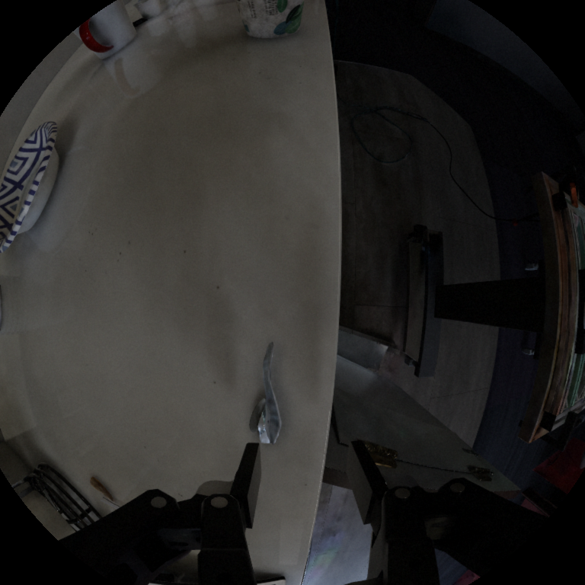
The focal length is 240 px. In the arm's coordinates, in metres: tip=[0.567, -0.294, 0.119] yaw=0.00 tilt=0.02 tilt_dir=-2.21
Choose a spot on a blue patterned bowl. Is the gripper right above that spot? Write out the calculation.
Blue patterned bowl: at (38, 210)
Going straight down, the gripper lands at: (303, 424)
Offset right in the picture ~ -0.267 m
Offset up in the picture ~ 0.165 m
Picture right, in the arm's axes = (cos(yaw), sin(yaw)) = (cos(0.00), sin(0.00)) = (1.000, 0.000)
Picture up, in the arm's axes = (-sin(yaw), cos(yaw)) = (0.000, 1.000)
Move = offset right * picture right + offset up * picture up = -0.267 * (1.000, 0.000) + 0.165 * (0.000, 1.000) = (-0.267, 0.165) m
Goal = tip + move = (0.567, -0.294) + (-0.267, 0.165) = (0.300, -0.129) m
Distance to move = sqrt((-0.267)**2 + 0.165**2) = 0.314 m
Lined up (within 0.02 m)? 0.314 >= 0.02, so no
